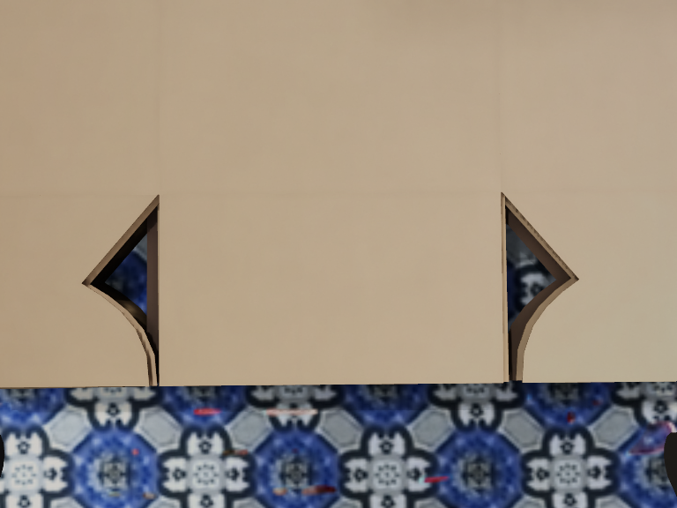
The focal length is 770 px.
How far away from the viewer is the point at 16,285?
29.6 cm

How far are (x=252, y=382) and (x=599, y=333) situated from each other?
0.442 feet

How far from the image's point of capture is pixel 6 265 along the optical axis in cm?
29.6

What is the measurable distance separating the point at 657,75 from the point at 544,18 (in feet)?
0.161

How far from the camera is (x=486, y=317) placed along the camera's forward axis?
0.974ft

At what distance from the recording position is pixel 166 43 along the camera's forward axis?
0.982ft

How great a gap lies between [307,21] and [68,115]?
99 mm

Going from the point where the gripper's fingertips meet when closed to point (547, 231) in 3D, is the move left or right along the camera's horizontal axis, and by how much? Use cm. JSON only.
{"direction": "right", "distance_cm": 8.1}

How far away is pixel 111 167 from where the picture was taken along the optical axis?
0.298m

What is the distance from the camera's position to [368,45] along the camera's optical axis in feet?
0.984

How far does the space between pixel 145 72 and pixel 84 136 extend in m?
0.034

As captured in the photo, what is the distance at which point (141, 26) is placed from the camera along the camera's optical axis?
0.983ft

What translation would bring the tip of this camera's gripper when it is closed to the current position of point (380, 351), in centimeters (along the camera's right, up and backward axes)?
(1.7, -1.1, -16.7)

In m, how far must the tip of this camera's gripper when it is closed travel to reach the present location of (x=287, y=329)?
0.169

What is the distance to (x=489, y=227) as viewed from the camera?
298 mm

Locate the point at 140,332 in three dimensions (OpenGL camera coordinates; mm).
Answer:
(-77, -31, -299)

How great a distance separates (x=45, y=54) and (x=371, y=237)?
0.475 feet

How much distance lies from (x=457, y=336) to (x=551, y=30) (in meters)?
0.124

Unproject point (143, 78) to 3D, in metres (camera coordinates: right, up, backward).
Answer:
(-0.076, 0.068, -0.299)

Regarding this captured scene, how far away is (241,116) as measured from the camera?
0.299 m

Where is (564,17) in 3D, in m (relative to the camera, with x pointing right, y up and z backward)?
(0.088, 0.092, -0.301)
